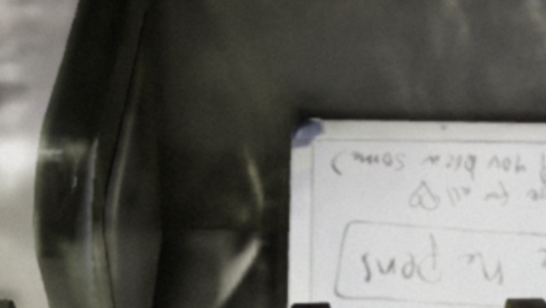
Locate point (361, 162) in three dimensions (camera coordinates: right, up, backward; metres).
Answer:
(0.052, -0.005, -0.517)

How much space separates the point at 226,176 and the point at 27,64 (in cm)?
24.4

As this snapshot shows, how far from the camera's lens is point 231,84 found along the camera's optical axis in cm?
51.5

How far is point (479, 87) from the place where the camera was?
50.9cm

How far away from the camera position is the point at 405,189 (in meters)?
0.510

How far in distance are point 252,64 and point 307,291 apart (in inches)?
5.20

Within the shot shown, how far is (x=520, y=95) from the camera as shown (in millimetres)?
513

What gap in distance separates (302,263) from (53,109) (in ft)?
0.678

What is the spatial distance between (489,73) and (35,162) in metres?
0.283

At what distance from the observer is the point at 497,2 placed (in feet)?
1.527

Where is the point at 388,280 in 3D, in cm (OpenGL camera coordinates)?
(6.4, -7.1, -48.8)

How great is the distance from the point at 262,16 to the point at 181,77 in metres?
0.065

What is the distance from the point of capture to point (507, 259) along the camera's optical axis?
0.491 metres

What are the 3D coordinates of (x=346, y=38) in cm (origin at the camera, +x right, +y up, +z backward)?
(4.0, 6.4, -48.6)

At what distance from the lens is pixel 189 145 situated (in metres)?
0.553

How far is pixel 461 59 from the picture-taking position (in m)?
0.495

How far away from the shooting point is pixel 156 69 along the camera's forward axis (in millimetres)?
508
